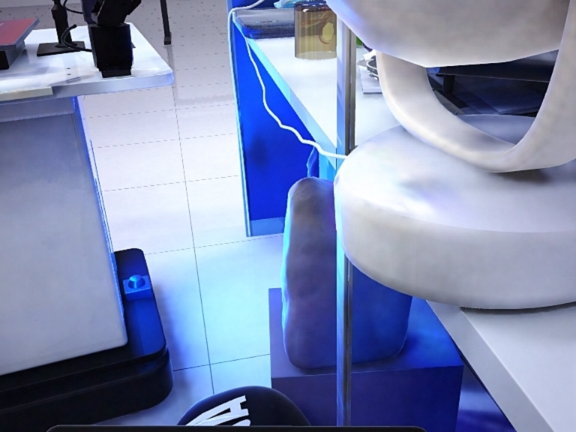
Can you tell if the laptop sleeve near (274, 19) is more than 3 m away from the camera? Write 1 for yes and 0 for no.
0
Is the distance from the camera to the white cable near (306, 141) smaller than the distance from the camera to the surface at (307, 259)? Write 1 for yes and 0 for no.
1
Okay, the surface at (181, 180) versus the surface at (385, 150): which one's closer to the camera?
surface at (385, 150)
What's the difference between how far the surface at (76, 333) is and how far the surface at (4, 103) is from the camera (metres)? Just the number.
0.345
Report the point-to-point distance between the laptop sleeve near (274, 19) and the white cable near (306, 141). I need it in metres. Just the number.
0.626
How far does the surface at (307, 259) sit from the surface at (181, 180) (metres)? Just the number.
1.726
